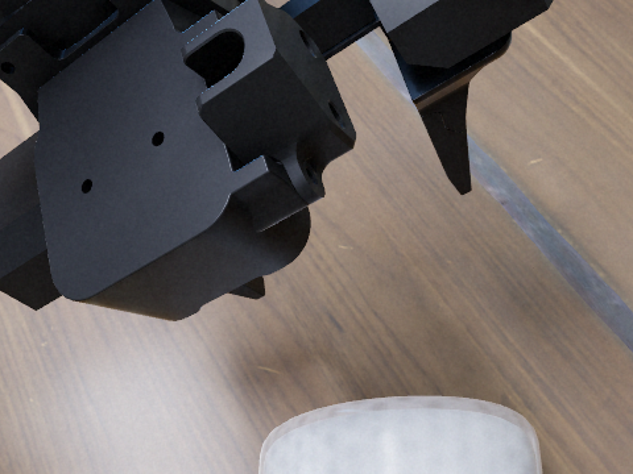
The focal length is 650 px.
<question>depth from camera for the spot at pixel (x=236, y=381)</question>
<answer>370 mm</answer>
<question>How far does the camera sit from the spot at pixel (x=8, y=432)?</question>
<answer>363 mm</answer>
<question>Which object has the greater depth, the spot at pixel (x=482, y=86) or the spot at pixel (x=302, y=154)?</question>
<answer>the spot at pixel (x=482, y=86)</answer>
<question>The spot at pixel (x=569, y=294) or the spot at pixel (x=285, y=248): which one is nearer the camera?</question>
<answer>the spot at pixel (x=285, y=248)</answer>
